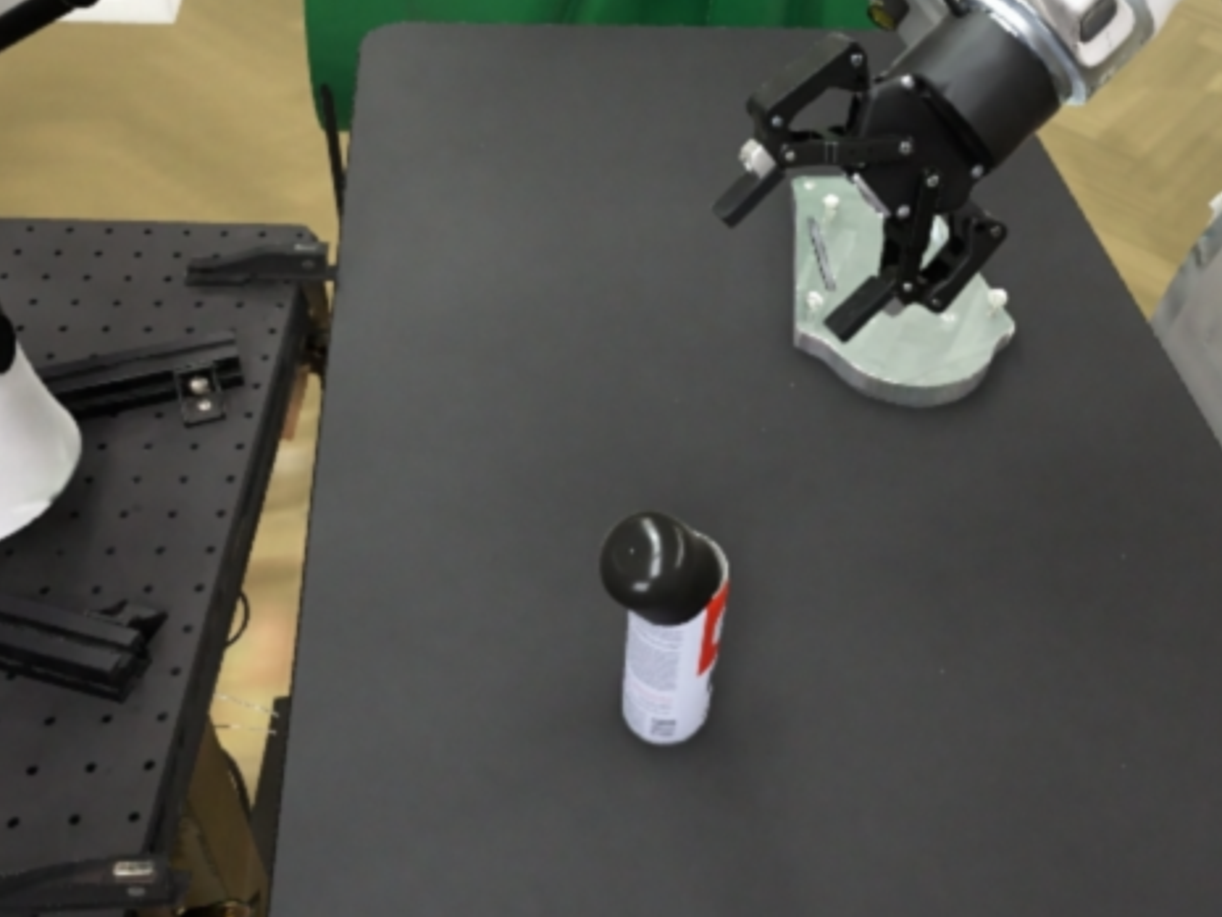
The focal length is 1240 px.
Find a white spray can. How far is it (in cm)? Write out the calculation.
Location: (679, 668)
Endpoints: (628, 631), (717, 645)
Apparent size = √((717 - 628)² + (645 - 631)²) = 90 px
True size ≈ 5.0 cm
Depth = focal length · true size / apparent size = 1240 · 5.0 / 90 = 68.9 cm
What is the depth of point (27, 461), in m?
0.74
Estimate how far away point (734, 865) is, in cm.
69.5
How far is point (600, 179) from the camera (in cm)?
115.2
